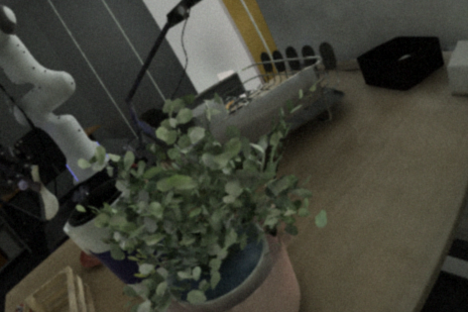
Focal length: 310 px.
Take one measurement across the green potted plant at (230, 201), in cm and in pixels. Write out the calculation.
Real size ≈ 13.4 cm
Edges: (96, 215), (312, 194)
Apparent size = √((312 − 96)² + (215 − 194)²) = 217 px
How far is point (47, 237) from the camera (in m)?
1.027
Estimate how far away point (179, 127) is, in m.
0.461
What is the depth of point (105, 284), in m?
0.495
